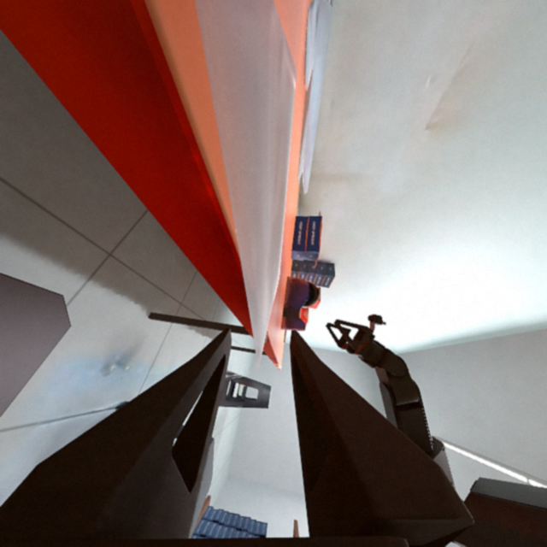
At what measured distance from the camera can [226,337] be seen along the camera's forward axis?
0.310ft

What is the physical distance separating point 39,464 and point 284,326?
0.455 meters

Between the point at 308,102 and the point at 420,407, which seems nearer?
the point at 308,102

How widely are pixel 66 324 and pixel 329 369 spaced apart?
0.664 metres

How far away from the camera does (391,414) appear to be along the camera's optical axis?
1.371ft

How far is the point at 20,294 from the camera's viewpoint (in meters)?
0.343

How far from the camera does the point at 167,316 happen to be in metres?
0.954

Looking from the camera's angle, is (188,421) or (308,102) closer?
(188,421)

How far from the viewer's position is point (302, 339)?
0.298 feet

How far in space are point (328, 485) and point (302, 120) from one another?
0.525 m

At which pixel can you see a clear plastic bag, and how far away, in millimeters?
[242,51], 31 millimeters

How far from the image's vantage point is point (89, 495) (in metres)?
0.028

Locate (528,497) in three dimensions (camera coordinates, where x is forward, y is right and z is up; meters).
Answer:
(0.257, 0.400, -0.352)

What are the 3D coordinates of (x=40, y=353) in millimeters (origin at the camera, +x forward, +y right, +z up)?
(381, -542, -186)

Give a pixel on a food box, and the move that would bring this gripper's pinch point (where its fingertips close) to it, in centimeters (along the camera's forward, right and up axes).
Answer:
(314, 225), offset (60.9, 18.9, 25.3)

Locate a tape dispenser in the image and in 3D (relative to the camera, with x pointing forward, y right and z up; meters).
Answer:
[291, 314], at (0.478, 0.054, -0.119)

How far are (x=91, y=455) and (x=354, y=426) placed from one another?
0.059 metres

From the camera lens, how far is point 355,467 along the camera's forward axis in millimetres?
34

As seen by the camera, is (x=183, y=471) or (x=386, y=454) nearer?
(x=386, y=454)

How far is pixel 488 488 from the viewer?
11.74 inches
